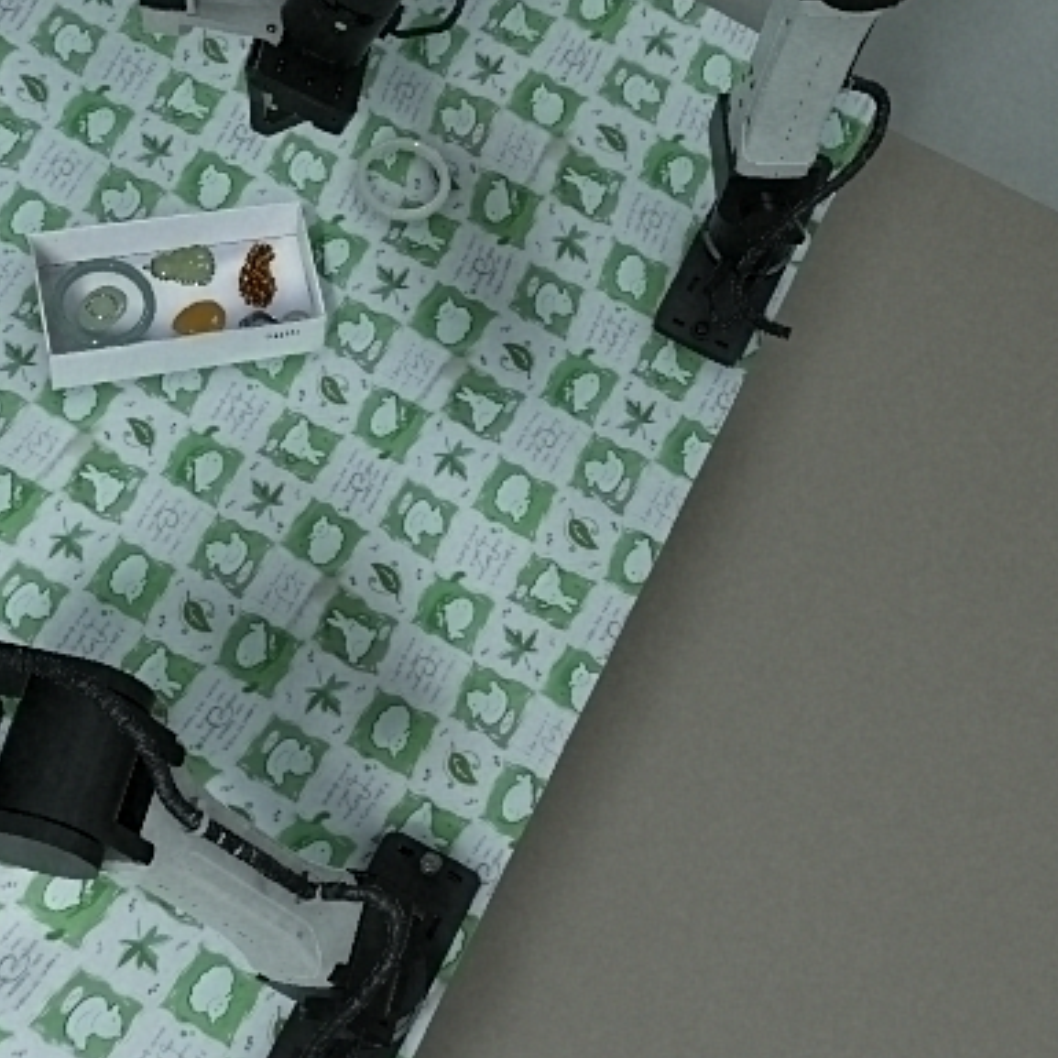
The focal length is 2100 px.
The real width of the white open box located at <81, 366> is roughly 0.1 metres.
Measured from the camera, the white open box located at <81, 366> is 1.4 metres away.
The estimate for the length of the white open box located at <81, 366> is 0.2 metres.
